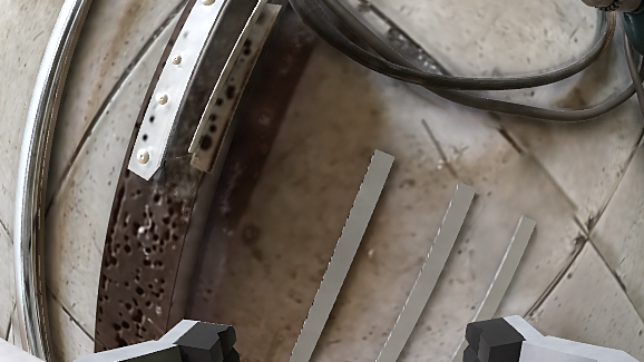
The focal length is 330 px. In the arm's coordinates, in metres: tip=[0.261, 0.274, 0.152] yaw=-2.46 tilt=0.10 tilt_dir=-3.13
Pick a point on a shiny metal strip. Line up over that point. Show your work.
Shiny metal strip: at (18, 234)
Going straight down, the gripper lands at: (337, 249)
Error right in the image ≈ -0.240 m
Error up in the image ≈ 0.003 m
Image right, in the arm's axes = (cos(yaw), sin(yaw)) = (cos(-2.46), sin(-2.46)) = (-0.777, -0.630)
Image up, in the arm's axes = (-sin(yaw), cos(yaw)) = (0.630, -0.777)
Move = error right × image right + error up × image up = -0.240 × (-0.777, -0.630) + 0.003 × (0.630, -0.777) = (0.188, 0.149) m
Goal = tip + move = (0.261, 0.274) + (0.188, 0.149) = (0.449, 0.423) m
Length of the move = √(0.188² + 0.149²) = 0.240 m
Lined up already (within 0.02 m)? 0.240 ≥ 0.02, so no
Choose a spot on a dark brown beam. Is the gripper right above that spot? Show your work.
Dark brown beam: at (174, 137)
Going straight down, the gripper lands at: (337, 249)
Error right in the image ≈ -0.078 m
Error up in the image ≈ 0.062 m
Image right, in the arm's axes = (cos(yaw), sin(yaw)) = (cos(-2.46), sin(-2.46)) = (-0.777, -0.630)
Image up, in the arm's axes = (-sin(yaw), cos(yaw)) = (0.630, -0.777)
Move = error right × image right + error up × image up = -0.078 × (-0.777, -0.630) + 0.062 × (0.630, -0.777) = (0.100, 0.001) m
Goal = tip + move = (0.261, 0.274) + (0.100, 0.001) = (0.361, 0.275) m
Length of the move = √(0.100² + 0.001²) = 0.100 m
Lined up (within 0.02 m)? 0.100 ≥ 0.02, so no
